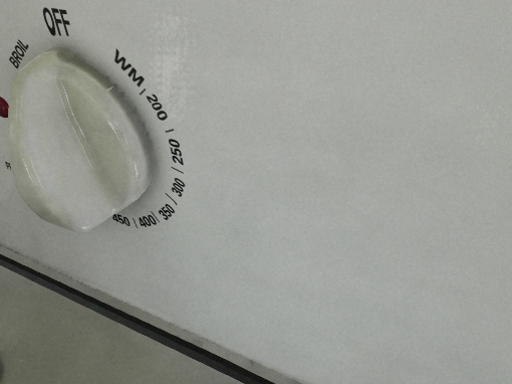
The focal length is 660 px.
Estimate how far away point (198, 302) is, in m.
0.212
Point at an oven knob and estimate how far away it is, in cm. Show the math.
Position in the image: (52, 107)
Edge pixels: (21, 68), (117, 213)
Size in pixels = √((117 - 21)² + (213 - 68)²) = 174 px
Actual size ≈ 5.1 cm
Distance from the camera = focal length · actual size / size in pixels = 660 · 5.1 / 174 = 19.3 cm
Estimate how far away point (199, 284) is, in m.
0.206
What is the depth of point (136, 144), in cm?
18.0
